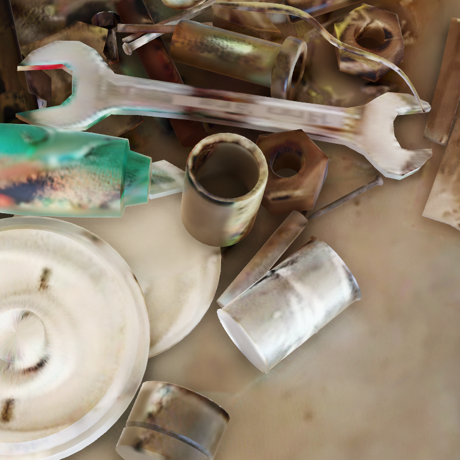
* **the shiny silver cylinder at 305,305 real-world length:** 4.9 cm
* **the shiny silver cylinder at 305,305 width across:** 2.7 cm
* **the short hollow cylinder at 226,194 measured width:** 2.9 cm
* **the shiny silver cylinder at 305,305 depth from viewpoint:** 59.5 cm
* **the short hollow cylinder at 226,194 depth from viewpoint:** 62.2 cm
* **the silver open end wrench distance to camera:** 63.3 cm
